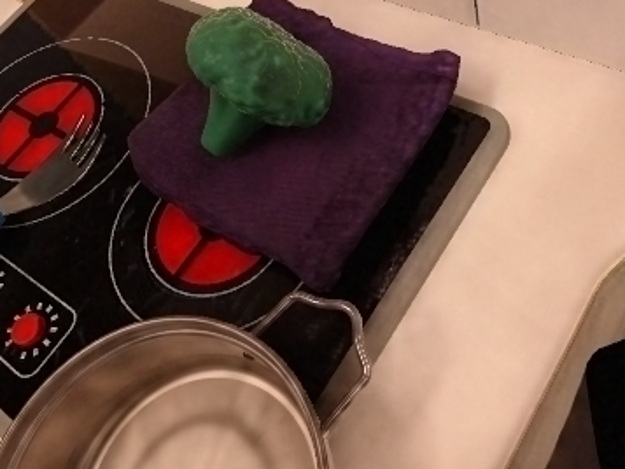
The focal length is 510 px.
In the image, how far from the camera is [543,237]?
16.5 cm

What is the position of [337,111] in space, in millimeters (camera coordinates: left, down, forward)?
(-10, -44, 186)

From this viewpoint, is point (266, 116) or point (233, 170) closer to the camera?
point (266, 116)

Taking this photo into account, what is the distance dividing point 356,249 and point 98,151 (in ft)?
0.410

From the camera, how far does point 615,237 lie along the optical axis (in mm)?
157

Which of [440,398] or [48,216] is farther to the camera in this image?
[48,216]

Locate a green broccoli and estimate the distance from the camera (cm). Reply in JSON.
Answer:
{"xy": [263, 65], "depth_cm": 15.3}

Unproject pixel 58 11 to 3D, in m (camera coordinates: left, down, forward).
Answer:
(0.132, -0.118, 0.300)

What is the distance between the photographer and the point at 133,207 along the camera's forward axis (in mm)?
221

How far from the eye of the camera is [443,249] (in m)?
0.173

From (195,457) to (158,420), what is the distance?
0.063 ft

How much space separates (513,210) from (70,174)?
0.186 m

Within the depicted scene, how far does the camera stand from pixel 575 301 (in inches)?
5.97

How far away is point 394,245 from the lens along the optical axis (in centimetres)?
17.6

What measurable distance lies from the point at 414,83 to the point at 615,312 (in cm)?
10.2

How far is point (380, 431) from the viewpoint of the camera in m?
0.154

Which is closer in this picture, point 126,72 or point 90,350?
point 90,350

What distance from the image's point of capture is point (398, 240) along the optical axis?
177 mm
